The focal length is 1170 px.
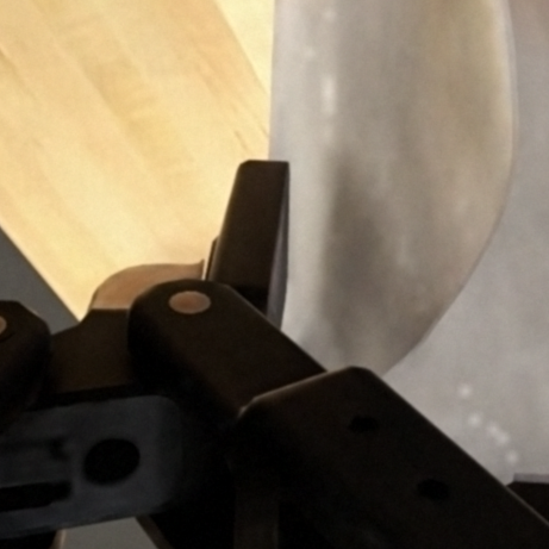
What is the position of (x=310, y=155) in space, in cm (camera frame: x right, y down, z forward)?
(0.6, -1.8, 17.9)

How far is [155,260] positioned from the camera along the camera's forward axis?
0.654 m

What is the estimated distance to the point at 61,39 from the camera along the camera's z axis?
55.0 cm

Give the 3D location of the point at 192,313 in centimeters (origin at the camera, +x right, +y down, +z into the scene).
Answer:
(-0.8, 0.4, 11.3)

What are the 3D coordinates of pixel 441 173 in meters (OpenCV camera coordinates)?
(0.017, -0.010, 0.118)

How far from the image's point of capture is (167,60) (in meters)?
0.552

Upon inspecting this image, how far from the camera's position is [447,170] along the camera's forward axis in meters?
0.116

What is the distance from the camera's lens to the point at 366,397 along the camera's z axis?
0.311 feet

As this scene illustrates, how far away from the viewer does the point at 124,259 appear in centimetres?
65.6

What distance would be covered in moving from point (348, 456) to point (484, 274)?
8.7cm

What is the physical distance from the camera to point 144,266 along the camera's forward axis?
0.133 meters

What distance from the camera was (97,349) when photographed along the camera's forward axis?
11.8 centimetres

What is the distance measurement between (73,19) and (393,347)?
1.441 ft

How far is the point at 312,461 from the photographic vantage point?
0.291ft
